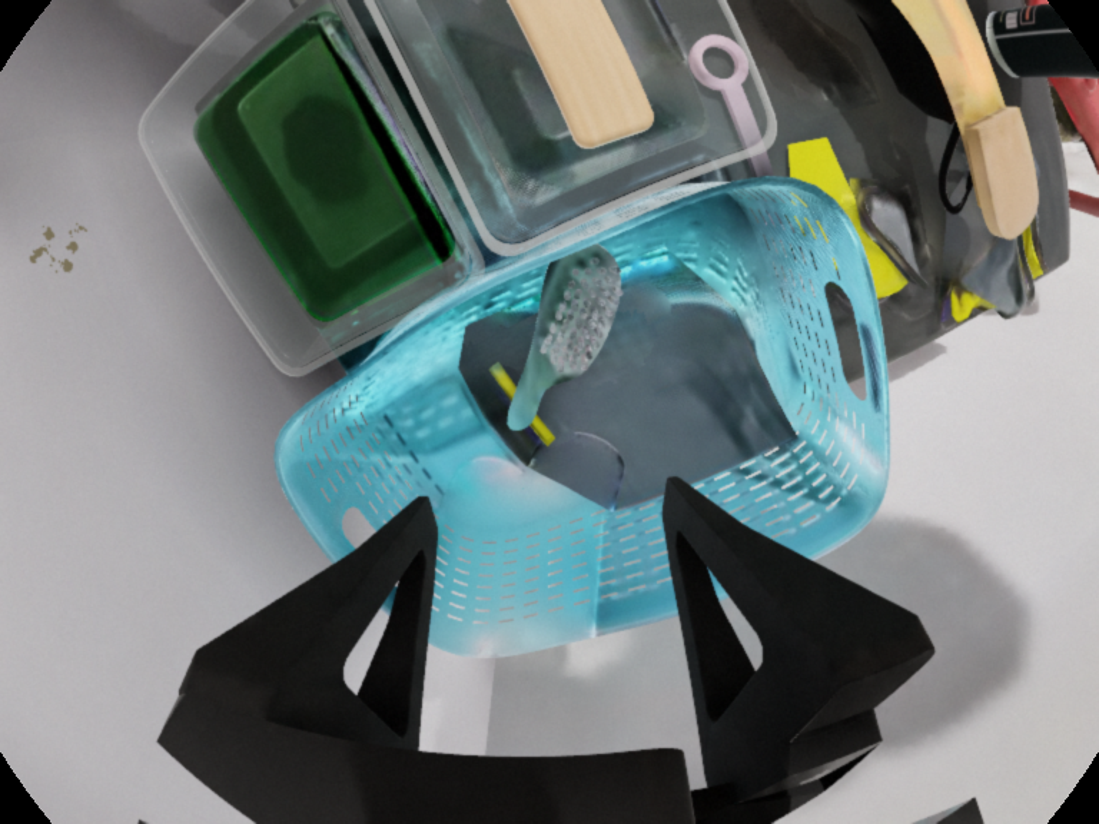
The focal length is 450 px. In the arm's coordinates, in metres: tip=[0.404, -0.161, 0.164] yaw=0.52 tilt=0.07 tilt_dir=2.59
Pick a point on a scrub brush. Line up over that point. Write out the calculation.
Scrub brush: at (571, 291)
Going straight down, the gripper lands at: (552, 359)
Error right in the image ≈ 0.011 m
Error up in the image ≈ 0.031 m
Image right, in the arm's axes = (cos(yaw), sin(yaw)) = (cos(0.52), sin(0.52)) = (0.868, 0.497)
Image up, in the arm's axes = (-sin(yaw), cos(yaw)) = (-0.497, 0.868)
Move = error right * image right + error up * image up = 0.011 * (0.868, 0.497) + 0.031 * (-0.497, 0.868) = (-0.006, 0.032) m
Goal = tip + move = (0.404, -0.161) + (-0.006, 0.032) = (0.398, -0.129) m
Length of the move = sqrt((-0.006)^2 + 0.032^2) = 0.033 m
Already lined up (within 0.02 m)? 0.033 >= 0.02, so no
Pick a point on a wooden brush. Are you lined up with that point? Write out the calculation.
Wooden brush: at (588, 105)
Going straight down, the gripper lands at: (552, 359)
Error right in the image ≈ 0.020 m
Error up in the image ≈ 0.117 m
Image right, in the arm's axes = (cos(yaw), sin(yaw)) = (cos(0.52), sin(0.52)) = (0.868, 0.497)
Image up, in the arm's axes = (-sin(yaw), cos(yaw)) = (-0.497, 0.868)
Move = error right * image right + error up * image up = 0.020 * (0.868, 0.497) + 0.117 * (-0.497, 0.868) = (-0.041, 0.111) m
Goal = tip + move = (0.404, -0.161) + (-0.041, 0.111) = (0.363, -0.050) m
Length of the move = sqrt((-0.041)^2 + 0.111^2) = 0.118 m
Lined up (within 0.02 m)? 0.118 >= 0.02, so no
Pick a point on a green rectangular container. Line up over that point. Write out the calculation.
Green rectangular container: at (305, 138)
Going straight down, the gripper lands at: (552, 359)
Error right in the image ≈ -0.119 m
Error up in the image ≈ 0.124 m
Image right, in the arm's axes = (cos(yaw), sin(yaw)) = (cos(0.52), sin(0.52)) = (0.868, 0.497)
Image up, in the arm's axes = (-sin(yaw), cos(yaw)) = (-0.497, 0.868)
Move = error right * image right + error up * image up = -0.119 * (0.868, 0.497) + 0.124 * (-0.497, 0.868) = (-0.165, 0.048) m
Goal = tip + move = (0.404, -0.161) + (-0.165, 0.048) = (0.239, -0.113) m
Length of the move = sqrt((-0.165)^2 + 0.048^2) = 0.172 m
Already lined up (within 0.02 m)? 0.172 >= 0.02, so no
